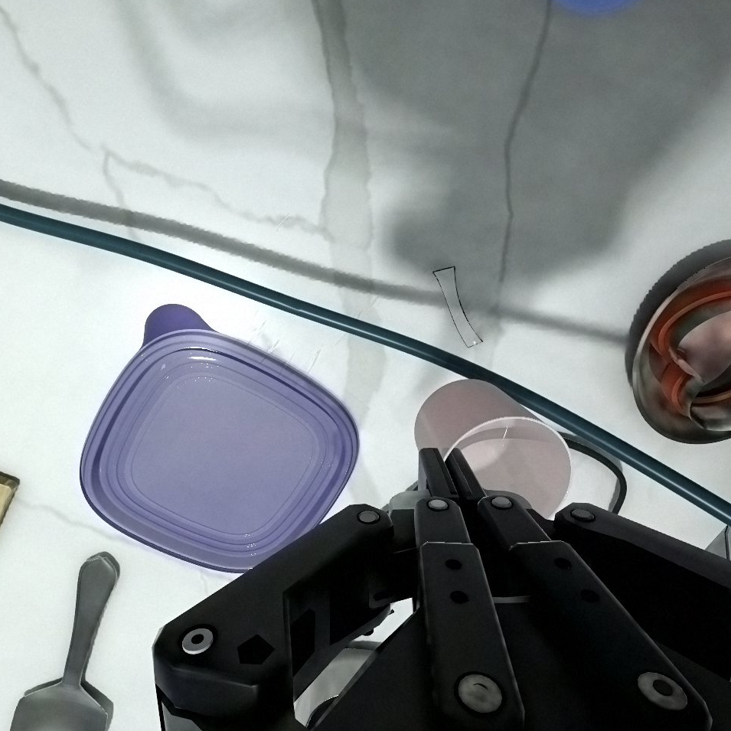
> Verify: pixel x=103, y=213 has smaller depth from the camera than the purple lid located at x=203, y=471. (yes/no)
yes
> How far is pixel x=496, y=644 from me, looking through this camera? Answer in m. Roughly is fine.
Maybe 0.07 m.
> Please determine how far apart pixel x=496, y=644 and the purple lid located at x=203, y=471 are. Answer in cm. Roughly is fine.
29 cm or so.
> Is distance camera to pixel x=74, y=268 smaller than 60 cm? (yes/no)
yes
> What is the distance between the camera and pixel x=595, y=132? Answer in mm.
Maybe 290 mm.
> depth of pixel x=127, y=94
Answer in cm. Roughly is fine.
That's 26 cm.
